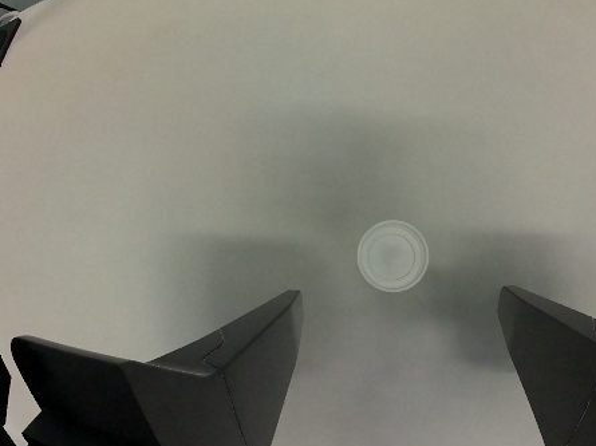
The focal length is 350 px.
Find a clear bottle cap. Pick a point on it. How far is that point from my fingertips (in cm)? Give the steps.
Where the fingertips would meet: pixel (403, 305), depth ≈ 10.5 cm
Clear bottle cap: pixel (386, 264), depth ≈ 15.4 cm
Ahead = object depth - fingertip depth = 15.4 - 10.5 = 4.9 cm
Right of the fingertips ≈ 0.1 cm
Down from the fingertips ≈ -0.8 cm
Distance = sqrt(ahead^2 + right^2 + down^2) = sqrt(4.9^2 + 0.1^2 + (-0.8)^2) = 5.0 cm
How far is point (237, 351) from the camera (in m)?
0.062
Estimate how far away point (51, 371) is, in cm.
3.5
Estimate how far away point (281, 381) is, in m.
0.083
